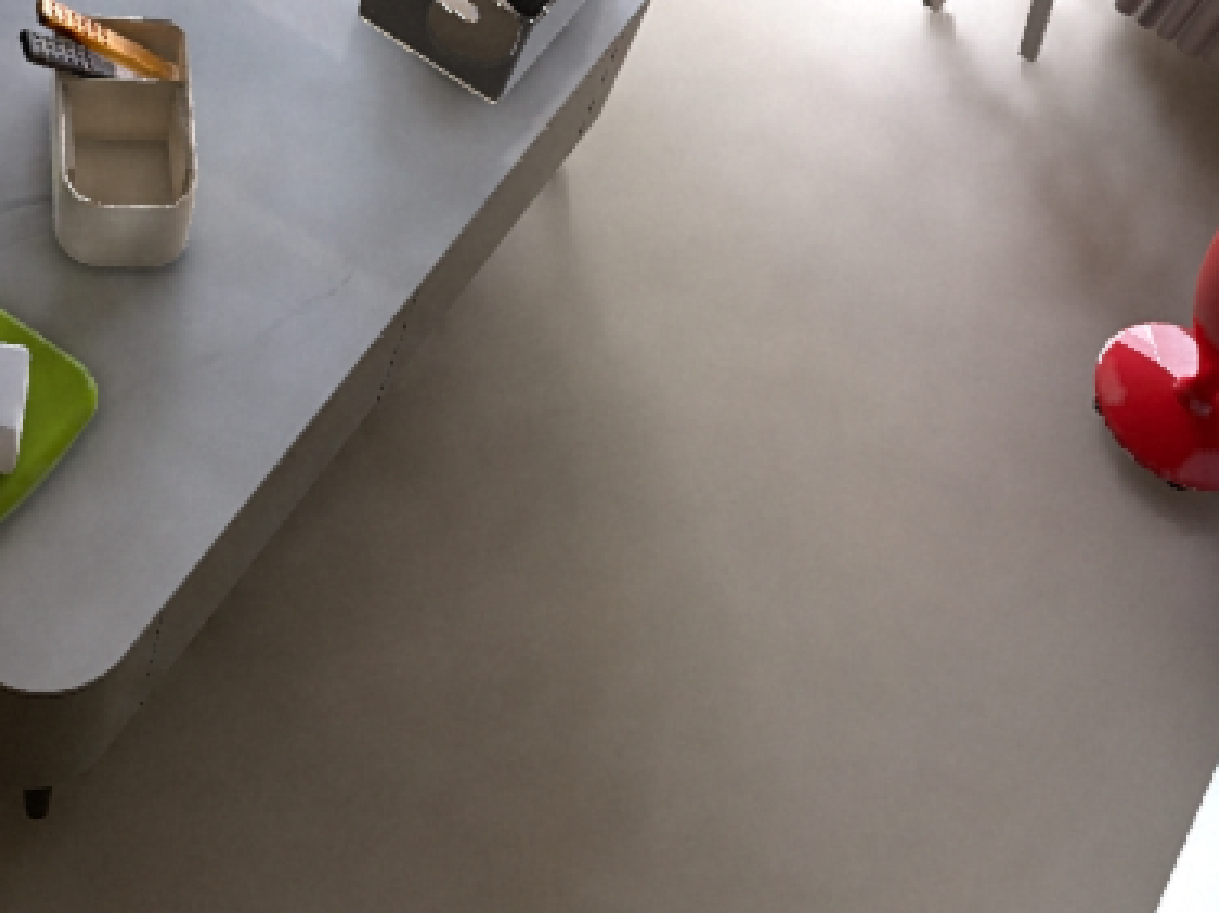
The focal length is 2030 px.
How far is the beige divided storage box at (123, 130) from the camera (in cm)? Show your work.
True span ~ 24.2 cm
Edges: (123, 16), (123, 266)
Span in the image = 266 - 16 = 250 px
Distance = focal length * true span / span in the image = 2030 * 24.2 / 250 = 196.5 cm
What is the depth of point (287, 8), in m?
2.108
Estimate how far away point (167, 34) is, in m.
1.944
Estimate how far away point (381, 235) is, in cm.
199.9
